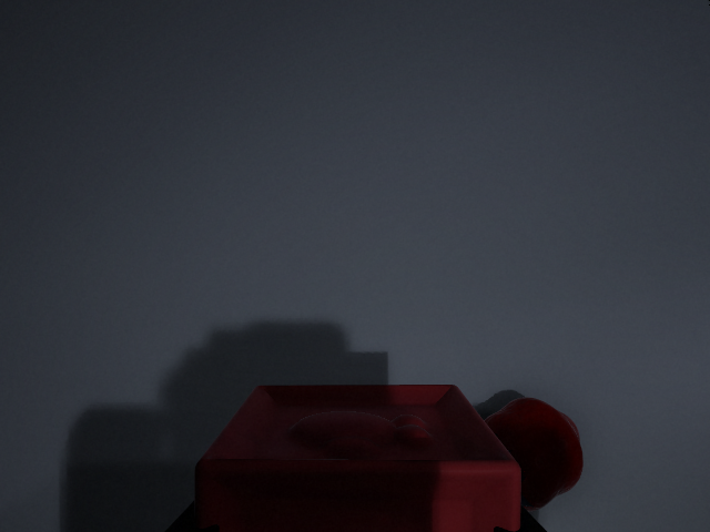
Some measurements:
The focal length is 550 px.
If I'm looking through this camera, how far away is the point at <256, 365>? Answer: 270 mm
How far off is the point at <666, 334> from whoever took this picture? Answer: 272 mm
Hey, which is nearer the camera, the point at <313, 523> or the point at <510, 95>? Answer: The point at <313, 523>
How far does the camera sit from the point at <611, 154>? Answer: 305 mm
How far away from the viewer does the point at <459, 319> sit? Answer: 276 mm
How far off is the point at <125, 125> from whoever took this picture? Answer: 315 mm
